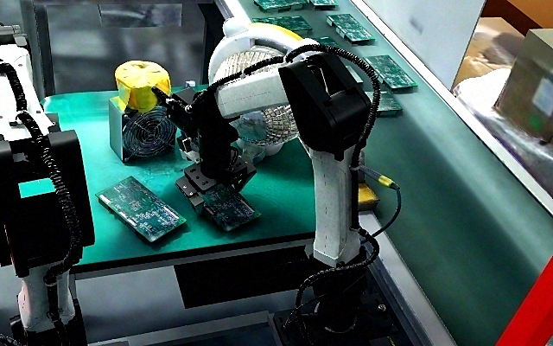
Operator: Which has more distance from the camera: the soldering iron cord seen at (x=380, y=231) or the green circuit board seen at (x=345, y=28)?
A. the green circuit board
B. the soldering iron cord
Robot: A
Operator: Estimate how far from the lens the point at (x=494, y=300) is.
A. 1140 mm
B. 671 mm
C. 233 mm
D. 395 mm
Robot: A
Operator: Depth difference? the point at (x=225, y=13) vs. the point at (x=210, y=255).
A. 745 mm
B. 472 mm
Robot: A
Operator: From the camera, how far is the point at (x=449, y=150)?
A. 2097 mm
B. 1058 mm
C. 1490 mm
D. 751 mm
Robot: C
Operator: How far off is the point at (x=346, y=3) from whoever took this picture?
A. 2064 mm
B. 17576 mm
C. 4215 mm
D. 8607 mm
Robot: A
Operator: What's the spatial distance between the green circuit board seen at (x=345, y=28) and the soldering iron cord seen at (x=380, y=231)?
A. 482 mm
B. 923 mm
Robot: B
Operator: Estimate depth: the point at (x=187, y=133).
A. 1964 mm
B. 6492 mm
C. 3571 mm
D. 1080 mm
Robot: D
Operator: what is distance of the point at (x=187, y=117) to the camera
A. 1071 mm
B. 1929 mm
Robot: A
